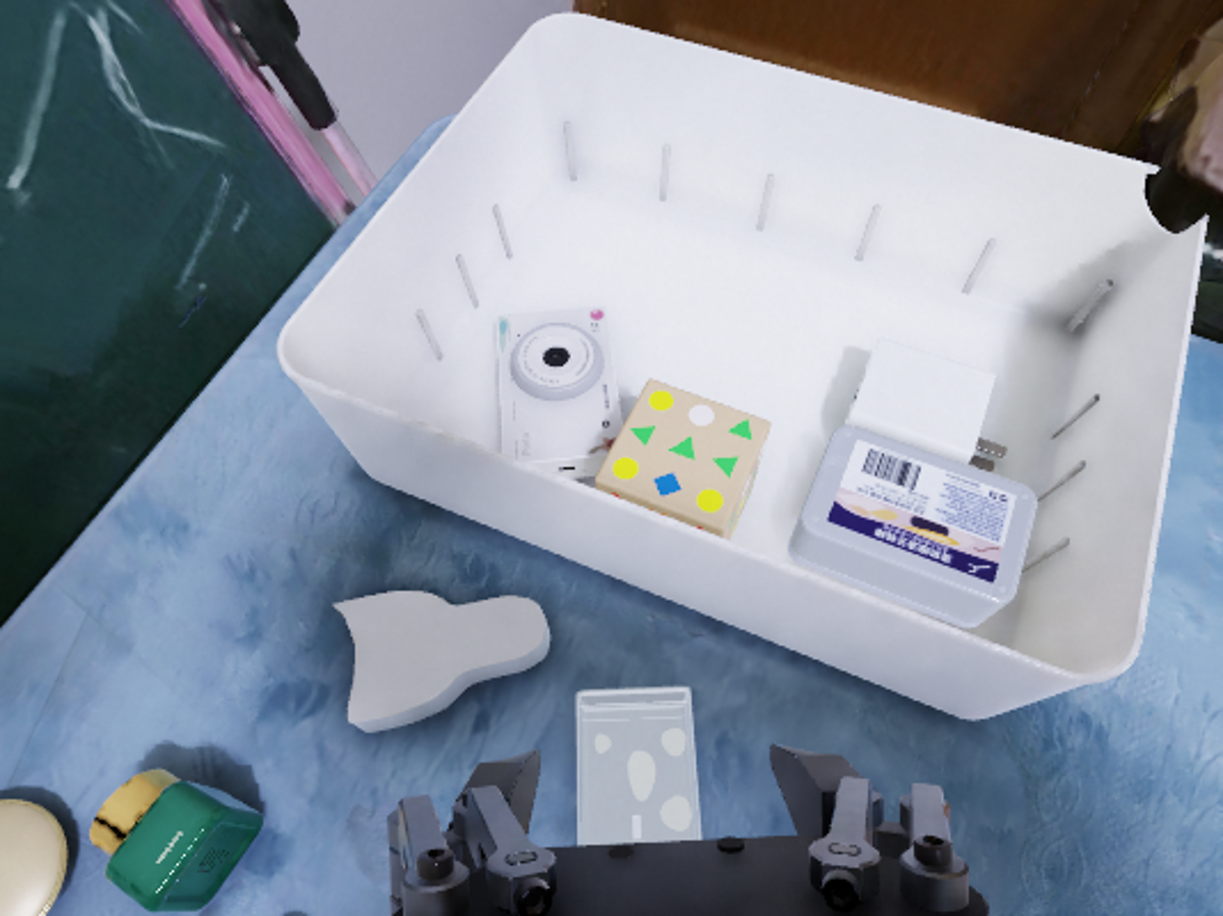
Determine whether the floss pick box near [871, 532] is narrower than 1 in. Answer yes or no. Answer: No.
how far away is the green bottle near [195, 859] from the camera in this shot
(in inches) Roughly is fine. Answer: 10 in.
